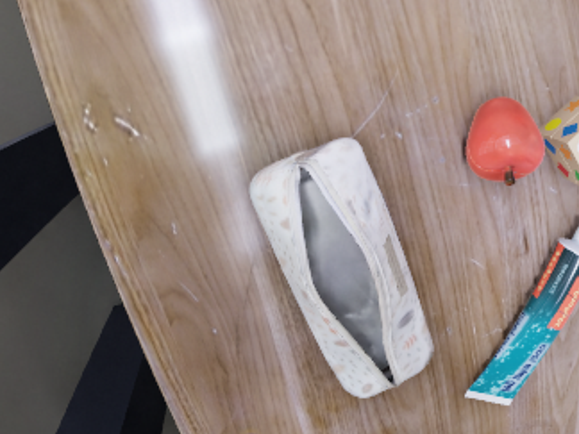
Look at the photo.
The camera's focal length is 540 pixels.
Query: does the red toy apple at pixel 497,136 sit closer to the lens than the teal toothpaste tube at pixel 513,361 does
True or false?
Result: true
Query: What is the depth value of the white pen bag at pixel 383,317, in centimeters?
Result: approximately 39.0cm
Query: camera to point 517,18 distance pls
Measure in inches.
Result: approximately 14.4in
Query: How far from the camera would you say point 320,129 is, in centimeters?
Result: approximately 38.2cm
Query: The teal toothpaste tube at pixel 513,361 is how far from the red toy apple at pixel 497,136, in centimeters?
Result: approximately 20.9cm
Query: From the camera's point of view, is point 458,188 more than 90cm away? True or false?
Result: false
